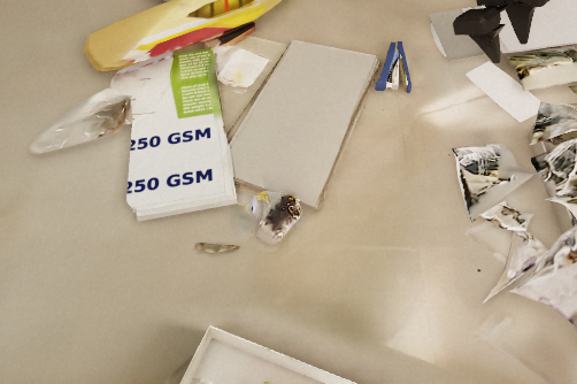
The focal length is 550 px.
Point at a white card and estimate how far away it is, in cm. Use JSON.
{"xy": [491, 74], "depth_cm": 98.2}
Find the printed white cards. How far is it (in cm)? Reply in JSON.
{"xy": [174, 208], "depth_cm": 87.3}
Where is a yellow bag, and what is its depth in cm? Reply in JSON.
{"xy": [227, 5], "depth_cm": 110.4}
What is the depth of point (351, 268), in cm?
79.7
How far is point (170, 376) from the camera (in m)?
0.735
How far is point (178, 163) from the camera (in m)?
0.919
